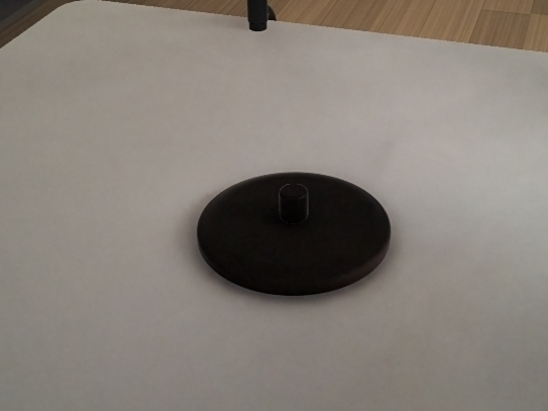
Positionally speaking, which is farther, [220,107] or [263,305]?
[220,107]

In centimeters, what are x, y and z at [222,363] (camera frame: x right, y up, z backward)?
(-2.7, -8.3, -47.4)

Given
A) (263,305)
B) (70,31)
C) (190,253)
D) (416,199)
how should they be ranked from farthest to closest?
(70,31) > (416,199) > (190,253) > (263,305)

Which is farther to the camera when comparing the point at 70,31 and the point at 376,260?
the point at 70,31

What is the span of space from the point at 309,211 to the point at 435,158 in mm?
127

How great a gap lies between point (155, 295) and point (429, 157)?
0.769ft

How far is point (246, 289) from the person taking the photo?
20.64 inches

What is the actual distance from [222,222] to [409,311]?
0.130 metres

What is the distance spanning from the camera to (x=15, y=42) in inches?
32.39

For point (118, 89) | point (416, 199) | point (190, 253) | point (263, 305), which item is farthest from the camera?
point (118, 89)

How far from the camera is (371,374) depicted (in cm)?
46.5

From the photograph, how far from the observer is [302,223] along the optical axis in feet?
1.818

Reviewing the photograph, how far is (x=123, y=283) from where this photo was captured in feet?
1.743

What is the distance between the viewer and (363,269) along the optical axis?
52.5cm

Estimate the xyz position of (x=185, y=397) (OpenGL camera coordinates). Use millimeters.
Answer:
(-45, -97, -455)

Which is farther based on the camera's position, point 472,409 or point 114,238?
point 114,238

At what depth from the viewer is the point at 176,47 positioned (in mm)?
807

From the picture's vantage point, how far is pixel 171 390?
45.9 centimetres

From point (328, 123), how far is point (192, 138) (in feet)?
0.345

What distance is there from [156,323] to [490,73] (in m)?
0.396

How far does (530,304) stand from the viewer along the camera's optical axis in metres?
0.508

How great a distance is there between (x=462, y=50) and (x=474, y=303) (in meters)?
0.345

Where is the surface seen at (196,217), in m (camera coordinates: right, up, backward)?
(-0.051, -0.008, -0.586)
